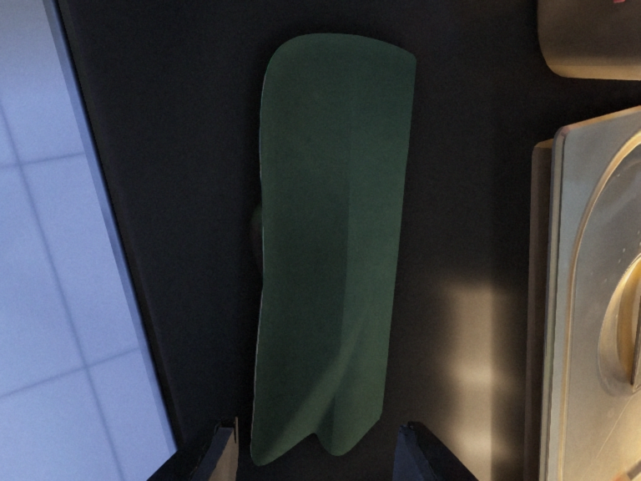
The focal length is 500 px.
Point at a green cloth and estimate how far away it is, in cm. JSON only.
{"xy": [327, 354], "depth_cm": 22.6}
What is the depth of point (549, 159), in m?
0.281
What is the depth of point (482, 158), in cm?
26.9
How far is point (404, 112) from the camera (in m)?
0.224
